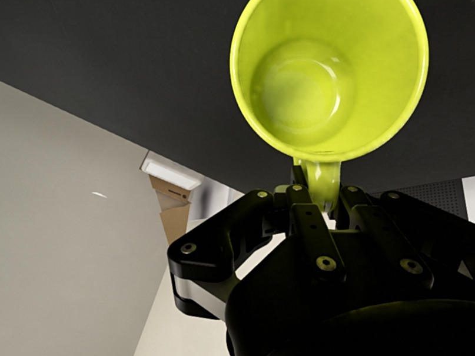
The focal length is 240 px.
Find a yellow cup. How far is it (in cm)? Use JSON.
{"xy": [352, 90], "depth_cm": 18.2}
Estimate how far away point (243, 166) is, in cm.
49.7
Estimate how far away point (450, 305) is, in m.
0.039
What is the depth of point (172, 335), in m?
1.561
